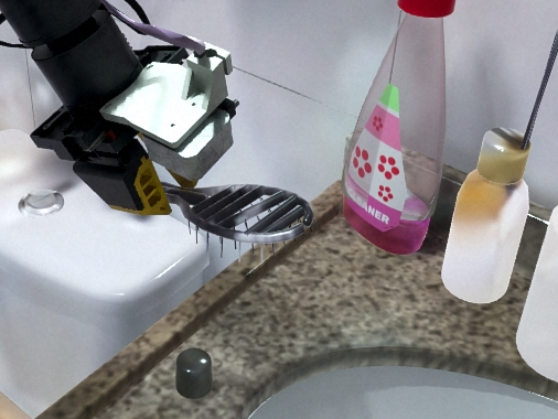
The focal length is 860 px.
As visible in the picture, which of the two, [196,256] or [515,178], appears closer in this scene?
[515,178]

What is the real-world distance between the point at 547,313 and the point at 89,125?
0.325m

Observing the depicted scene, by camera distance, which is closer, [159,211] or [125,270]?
[159,211]

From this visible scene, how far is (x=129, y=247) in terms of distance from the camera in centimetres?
93.7

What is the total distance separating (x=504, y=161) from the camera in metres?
0.592

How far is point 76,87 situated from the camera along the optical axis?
1.728 ft

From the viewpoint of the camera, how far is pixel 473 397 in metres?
0.641

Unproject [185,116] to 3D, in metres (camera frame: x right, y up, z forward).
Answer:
(-0.055, 0.055, 0.502)

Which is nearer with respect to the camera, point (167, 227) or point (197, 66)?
point (197, 66)

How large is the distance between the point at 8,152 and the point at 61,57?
1.949 feet

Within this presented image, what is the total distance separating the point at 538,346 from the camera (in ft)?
1.967

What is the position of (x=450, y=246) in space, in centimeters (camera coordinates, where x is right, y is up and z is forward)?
(12.9, -2.8, 65.3)

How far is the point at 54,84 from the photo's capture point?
0.532 metres

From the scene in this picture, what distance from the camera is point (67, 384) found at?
1020 mm

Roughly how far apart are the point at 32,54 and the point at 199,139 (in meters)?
0.128

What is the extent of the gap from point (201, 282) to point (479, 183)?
0.450 m

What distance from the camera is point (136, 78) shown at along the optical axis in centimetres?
54.3

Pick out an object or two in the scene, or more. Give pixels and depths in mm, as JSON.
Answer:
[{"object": "clear round disc", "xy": [36, 205], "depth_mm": 981}, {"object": "black hairbrush", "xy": [208, 218], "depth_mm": 552}, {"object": "reed diffuser bottle", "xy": [476, 270], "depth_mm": 641}, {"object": "small dark cap", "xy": [188, 377], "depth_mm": 563}, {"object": "pink cleaner bottle", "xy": [388, 148], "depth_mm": 649}]
